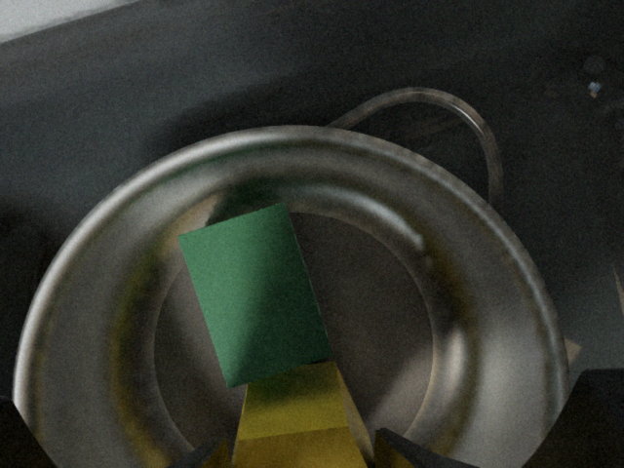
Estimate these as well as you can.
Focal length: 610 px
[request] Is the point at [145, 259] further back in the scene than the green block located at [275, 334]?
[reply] Yes.
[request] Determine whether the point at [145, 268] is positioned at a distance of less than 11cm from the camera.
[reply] No.
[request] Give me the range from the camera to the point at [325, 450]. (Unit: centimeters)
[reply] 13.6cm.
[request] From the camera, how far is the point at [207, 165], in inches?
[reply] 5.3in.
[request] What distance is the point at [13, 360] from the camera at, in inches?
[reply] 6.8in.
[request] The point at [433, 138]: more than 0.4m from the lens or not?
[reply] No.
